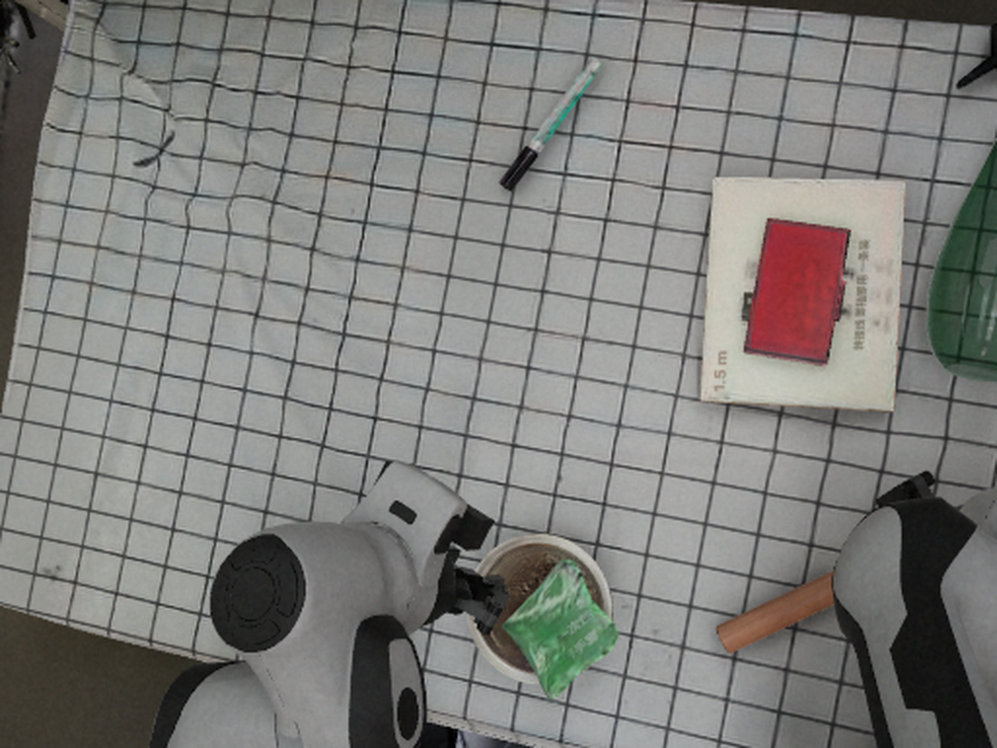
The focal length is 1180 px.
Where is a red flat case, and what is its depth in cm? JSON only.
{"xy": [785, 316], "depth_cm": 102.8}
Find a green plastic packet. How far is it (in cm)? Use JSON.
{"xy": [571, 622], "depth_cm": 104.6}
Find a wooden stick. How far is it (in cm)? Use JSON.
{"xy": [772, 614], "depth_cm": 104.0}
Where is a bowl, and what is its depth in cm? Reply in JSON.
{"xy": [507, 550], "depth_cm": 106.8}
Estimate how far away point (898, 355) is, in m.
1.05
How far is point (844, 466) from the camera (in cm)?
105.9
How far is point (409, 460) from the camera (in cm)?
114.6
